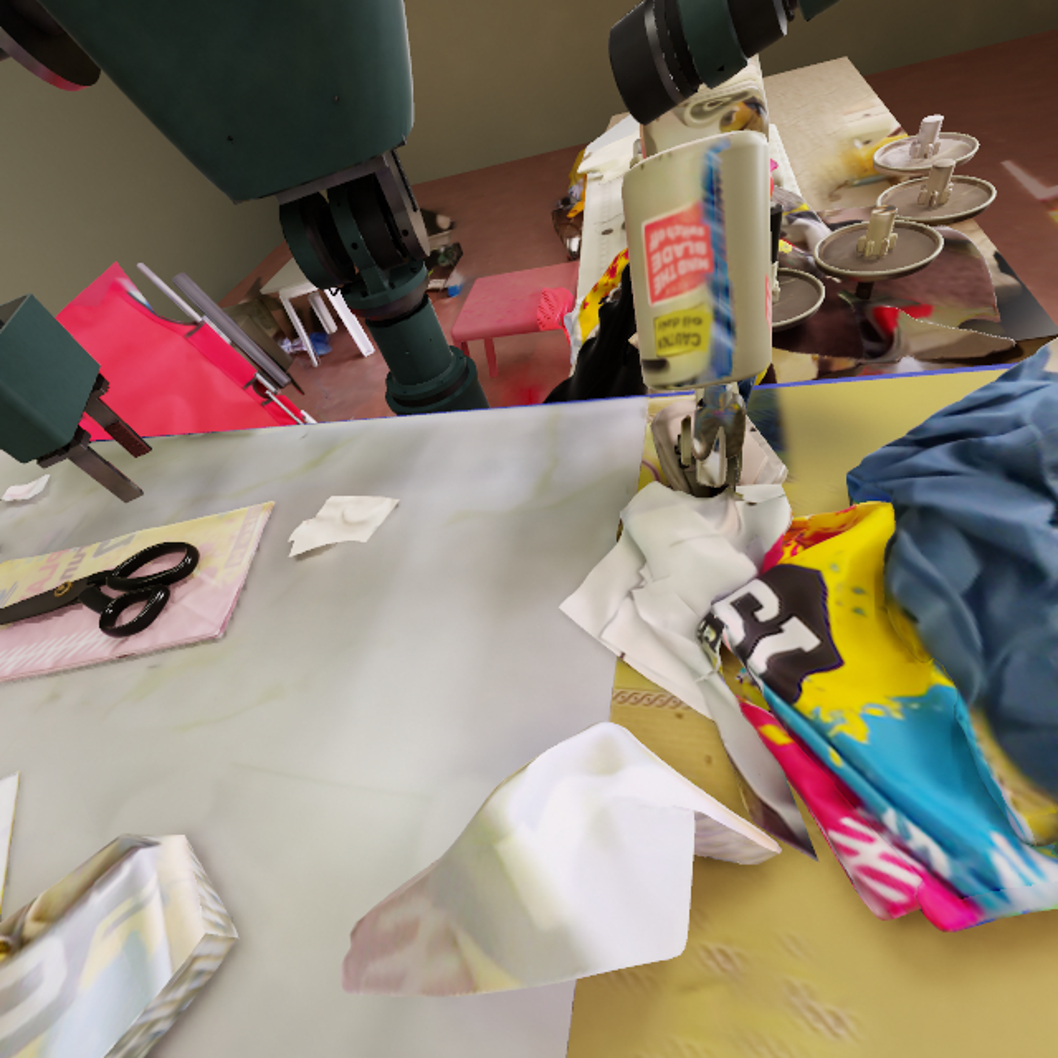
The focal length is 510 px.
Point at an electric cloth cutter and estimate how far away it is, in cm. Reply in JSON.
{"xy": [724, 207], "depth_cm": 24.6}
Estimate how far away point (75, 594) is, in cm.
48.0
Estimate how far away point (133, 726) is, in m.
0.384
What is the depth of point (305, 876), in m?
0.288
